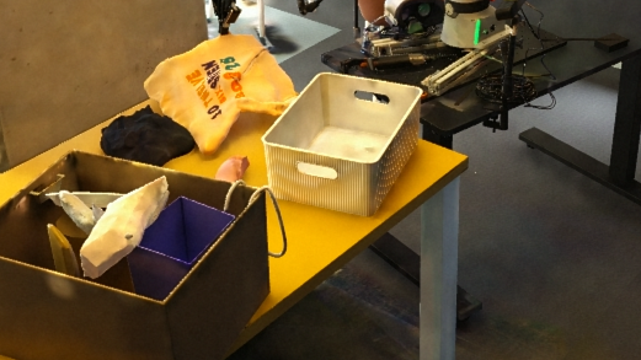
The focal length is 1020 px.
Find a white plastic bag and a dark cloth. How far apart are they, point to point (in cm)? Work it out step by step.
White plastic bag: pixel (126, 231), depth ≈ 184.8 cm
Dark cloth: pixel (132, 134), depth ≈ 253.8 cm
Offset in the image plane ≈ 19.8 cm
Depth offset = 253.8 − 184.8 = 69.0 cm
Distance = √(offset in the image plane² + depth offset²) = √(19.8² + 69.0²) = 71.8 cm
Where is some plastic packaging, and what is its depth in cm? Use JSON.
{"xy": [78, 209], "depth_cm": 194.3}
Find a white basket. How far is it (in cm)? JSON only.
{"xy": [327, 118], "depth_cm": 275.0}
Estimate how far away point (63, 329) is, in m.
1.885
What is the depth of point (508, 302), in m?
3.217
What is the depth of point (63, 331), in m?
1.887
